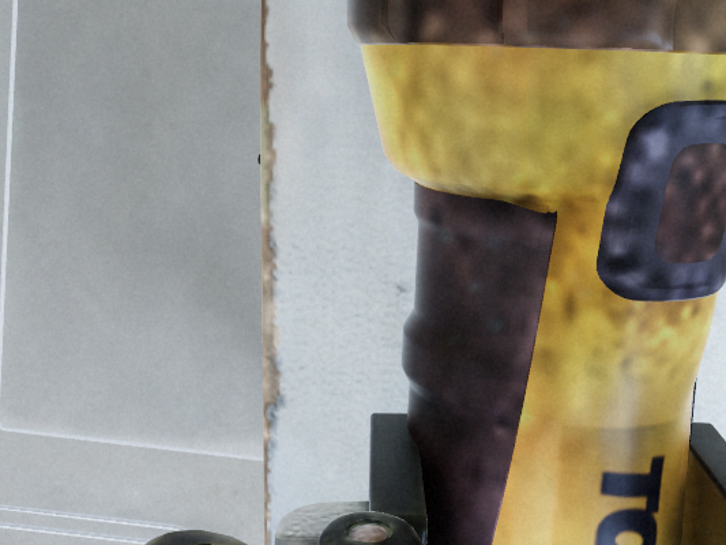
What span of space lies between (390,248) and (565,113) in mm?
84

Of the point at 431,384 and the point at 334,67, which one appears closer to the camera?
the point at 431,384

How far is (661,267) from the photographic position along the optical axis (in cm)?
12.7

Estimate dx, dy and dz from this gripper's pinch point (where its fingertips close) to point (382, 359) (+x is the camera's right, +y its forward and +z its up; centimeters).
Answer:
(-2.4, 3.8, 1.5)

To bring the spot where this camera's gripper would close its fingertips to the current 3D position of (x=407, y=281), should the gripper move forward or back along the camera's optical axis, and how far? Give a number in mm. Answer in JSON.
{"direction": "forward", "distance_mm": 34}

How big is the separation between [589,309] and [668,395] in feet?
0.058

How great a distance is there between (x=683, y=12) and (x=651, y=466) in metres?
0.060

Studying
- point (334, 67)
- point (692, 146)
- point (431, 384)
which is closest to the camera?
point (692, 146)

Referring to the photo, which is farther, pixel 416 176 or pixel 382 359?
pixel 382 359

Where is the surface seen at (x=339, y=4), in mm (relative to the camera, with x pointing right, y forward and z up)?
(-4, 193, 50)

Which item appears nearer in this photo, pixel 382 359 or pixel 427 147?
pixel 427 147

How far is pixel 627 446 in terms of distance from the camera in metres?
0.137

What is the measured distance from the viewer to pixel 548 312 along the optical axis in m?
0.134

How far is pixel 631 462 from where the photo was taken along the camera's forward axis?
13.8 cm

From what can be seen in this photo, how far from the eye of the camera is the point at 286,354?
0.207 metres

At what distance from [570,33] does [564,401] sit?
0.047 metres

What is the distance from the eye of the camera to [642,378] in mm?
133

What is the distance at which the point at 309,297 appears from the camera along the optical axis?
20.4 centimetres

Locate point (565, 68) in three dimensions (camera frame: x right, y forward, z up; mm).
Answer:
(23, 119, 23)

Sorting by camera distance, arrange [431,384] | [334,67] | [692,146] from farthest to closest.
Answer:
[334,67] > [431,384] > [692,146]

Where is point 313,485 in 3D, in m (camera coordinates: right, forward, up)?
(-0.010, 0.212, -0.044)

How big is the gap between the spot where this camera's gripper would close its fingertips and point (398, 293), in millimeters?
49

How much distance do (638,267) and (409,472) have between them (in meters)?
0.042

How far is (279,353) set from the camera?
0.207 meters

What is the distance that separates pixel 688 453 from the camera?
15.3cm

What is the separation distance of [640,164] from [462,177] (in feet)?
0.072
